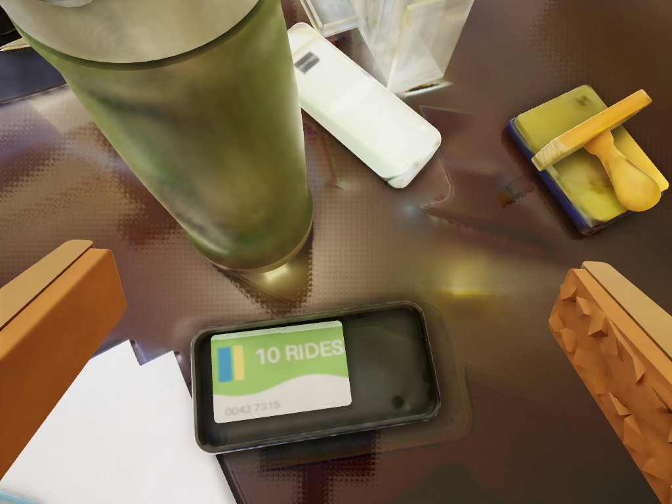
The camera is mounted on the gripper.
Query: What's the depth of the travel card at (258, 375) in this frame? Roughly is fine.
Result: Around 26 cm.
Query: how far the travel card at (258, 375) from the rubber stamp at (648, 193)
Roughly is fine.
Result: Around 27 cm.
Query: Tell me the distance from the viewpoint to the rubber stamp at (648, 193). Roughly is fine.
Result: 27 cm, roughly.
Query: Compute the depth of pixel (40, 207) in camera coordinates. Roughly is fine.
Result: 29 cm, roughly.
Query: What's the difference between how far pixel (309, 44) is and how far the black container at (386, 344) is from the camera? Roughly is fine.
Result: Around 4 cm, I think.
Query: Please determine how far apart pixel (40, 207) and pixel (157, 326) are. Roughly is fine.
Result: Roughly 12 cm in a straight line.
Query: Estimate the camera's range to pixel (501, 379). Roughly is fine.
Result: About 27 cm.
